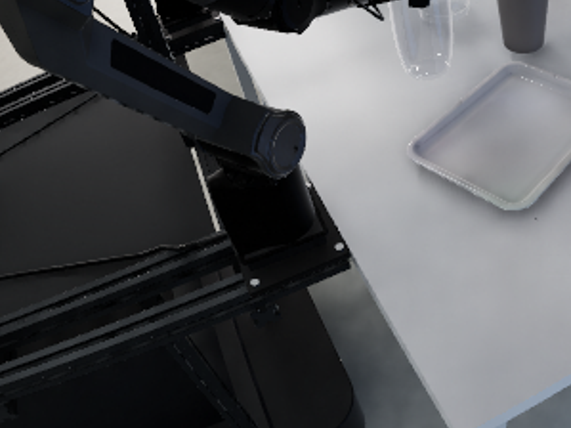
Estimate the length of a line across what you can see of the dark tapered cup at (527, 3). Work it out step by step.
Real span ≈ 7.2 cm
Edge pixels: (496, 3), (548, 3)
Apparent span = 548 − 496 = 52 px
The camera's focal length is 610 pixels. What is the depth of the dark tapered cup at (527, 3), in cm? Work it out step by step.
Distance from the camera = focal length × real span ÷ apparent span = 610 × 7.2 ÷ 52 = 84.5 cm
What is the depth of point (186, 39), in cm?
105.1
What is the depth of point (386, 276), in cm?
60.0
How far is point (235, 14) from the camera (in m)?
0.497
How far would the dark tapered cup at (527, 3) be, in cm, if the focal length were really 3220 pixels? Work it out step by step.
Distance from the camera = focal length × real span ÷ apparent span = 3220 × 7.2 ÷ 52 = 445.8 cm
